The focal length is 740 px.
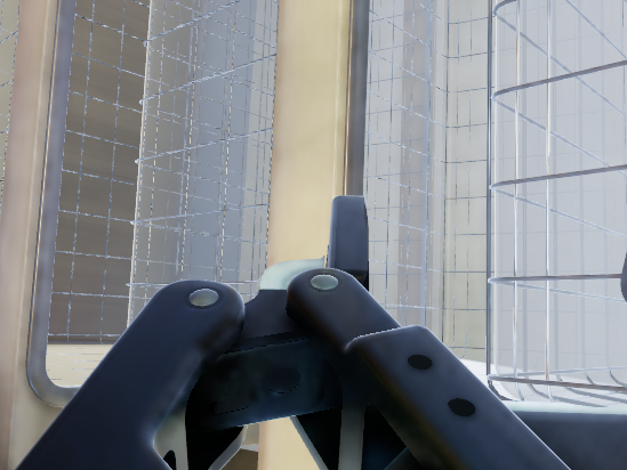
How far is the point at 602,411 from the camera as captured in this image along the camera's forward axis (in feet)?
0.310

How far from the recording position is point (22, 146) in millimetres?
442

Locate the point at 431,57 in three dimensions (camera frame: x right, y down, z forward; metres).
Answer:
(0.111, -0.167, 0.696)

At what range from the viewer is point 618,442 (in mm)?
88

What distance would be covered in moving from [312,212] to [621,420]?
202 millimetres

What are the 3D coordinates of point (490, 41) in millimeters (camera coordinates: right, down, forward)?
(69, -76, 289)

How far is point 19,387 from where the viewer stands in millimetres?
419

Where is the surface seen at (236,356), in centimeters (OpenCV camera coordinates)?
(-1.1, 1.8, 11.2)

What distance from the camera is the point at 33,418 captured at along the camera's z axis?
42.4cm

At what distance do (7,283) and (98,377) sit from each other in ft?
1.218

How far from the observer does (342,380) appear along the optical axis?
0.101 m

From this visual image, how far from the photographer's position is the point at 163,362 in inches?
3.84

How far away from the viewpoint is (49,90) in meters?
0.440

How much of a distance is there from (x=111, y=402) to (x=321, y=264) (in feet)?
0.173

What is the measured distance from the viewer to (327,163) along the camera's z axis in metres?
0.285

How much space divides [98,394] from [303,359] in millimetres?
35

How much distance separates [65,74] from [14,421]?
0.201 metres
